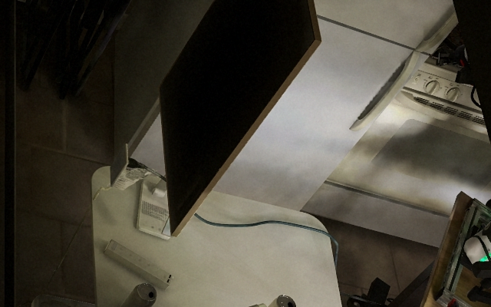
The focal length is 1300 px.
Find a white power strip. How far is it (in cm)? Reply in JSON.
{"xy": [153, 271], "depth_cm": 356.8}
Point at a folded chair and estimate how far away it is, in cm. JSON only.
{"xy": [26, 47], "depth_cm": 497.7}
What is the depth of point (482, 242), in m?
4.171
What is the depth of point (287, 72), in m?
2.688
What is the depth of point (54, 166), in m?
4.685
